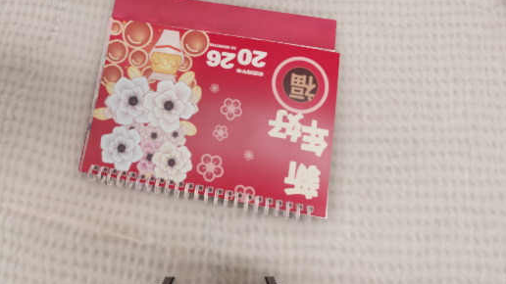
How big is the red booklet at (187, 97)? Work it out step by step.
Actual size ≈ 20.7 cm
Opposite edges: (97, 81), (334, 124)
Size in the image = sqrt((334 - 97)^2 + (124 - 81)^2) = 241 px
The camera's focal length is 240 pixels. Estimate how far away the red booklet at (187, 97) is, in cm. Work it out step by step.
Depth = focal length * actual size / size in the image = 240 * 20.7 / 241 = 20.6 cm
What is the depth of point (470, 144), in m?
0.22
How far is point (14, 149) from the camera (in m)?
0.22
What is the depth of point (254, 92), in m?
0.21
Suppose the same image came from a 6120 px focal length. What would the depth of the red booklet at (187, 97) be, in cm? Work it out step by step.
Depth = focal length * actual size / size in the image = 6120 * 20.7 / 241 = 525.7 cm
